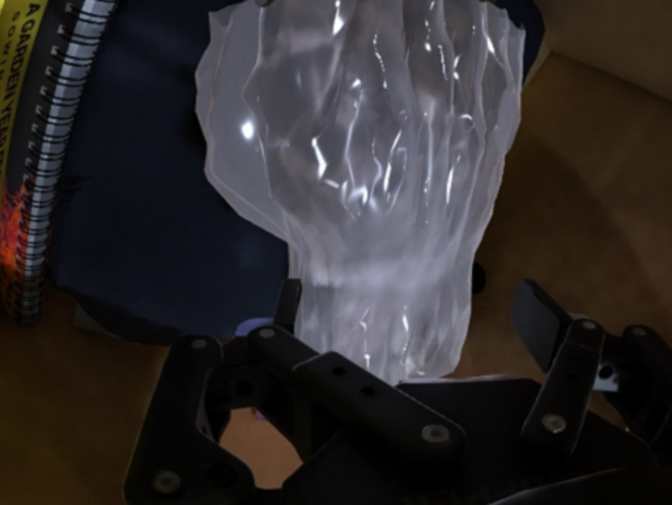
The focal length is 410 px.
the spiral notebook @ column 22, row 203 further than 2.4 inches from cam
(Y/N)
Y.

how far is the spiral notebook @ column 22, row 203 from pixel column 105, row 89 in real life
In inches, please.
2.6

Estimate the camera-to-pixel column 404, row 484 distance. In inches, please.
2.5

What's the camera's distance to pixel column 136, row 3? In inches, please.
4.8

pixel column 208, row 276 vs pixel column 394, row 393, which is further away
pixel column 208, row 276

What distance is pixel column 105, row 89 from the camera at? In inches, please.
5.4

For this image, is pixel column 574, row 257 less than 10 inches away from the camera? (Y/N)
Y.

